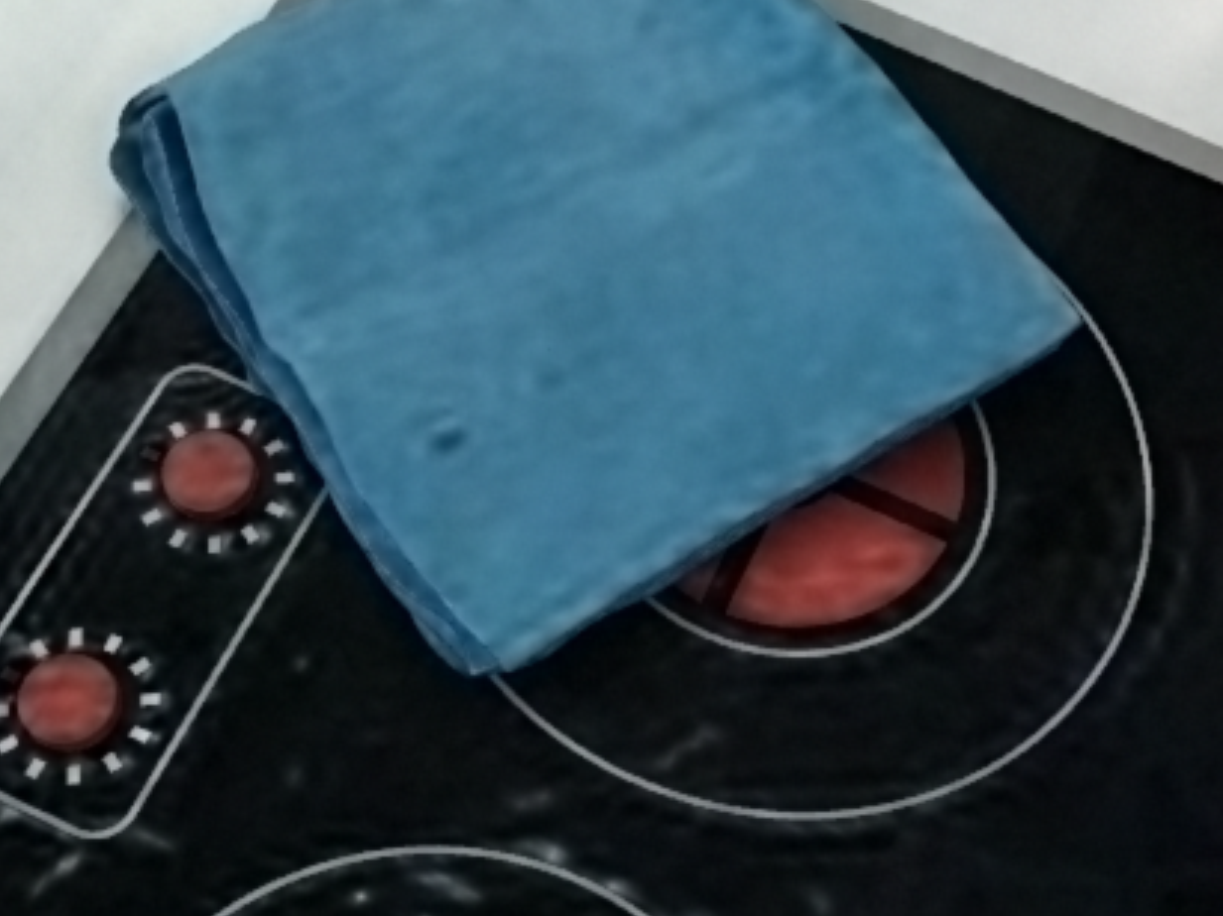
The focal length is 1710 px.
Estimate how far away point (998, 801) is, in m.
0.23
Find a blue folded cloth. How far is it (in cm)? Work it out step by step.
Pixel: (623, 171)
Edges: (293, 421), (859, 47)
Apparent span = √((859 − 293)² + (421 − 47)²) = 678 px
Actual span ≈ 10.4 cm
Distance from the camera = focal length × actual span / apparent span = 1710 × 10.4 / 678 = 26.2 cm
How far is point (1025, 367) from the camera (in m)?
0.26
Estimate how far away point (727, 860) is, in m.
0.23
